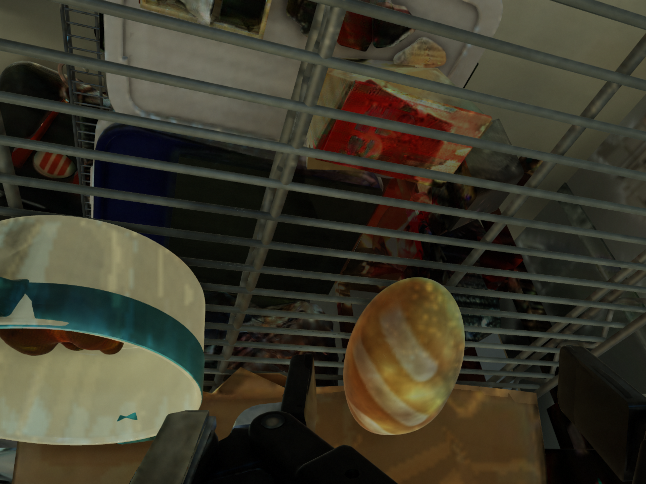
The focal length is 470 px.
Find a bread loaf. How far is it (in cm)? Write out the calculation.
Pixel: (397, 350)
Edges: (348, 342), (460, 370)
Span in pixels = √((460 − 348)² + (370 − 342)²) = 115 px
Real span ≈ 5.8 cm
Distance = focal length × real span ÷ span in pixels = 470 × 5.8 ÷ 115 = 23.7 cm
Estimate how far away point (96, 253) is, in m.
0.192
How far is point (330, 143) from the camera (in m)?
0.463
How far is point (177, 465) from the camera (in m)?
0.091
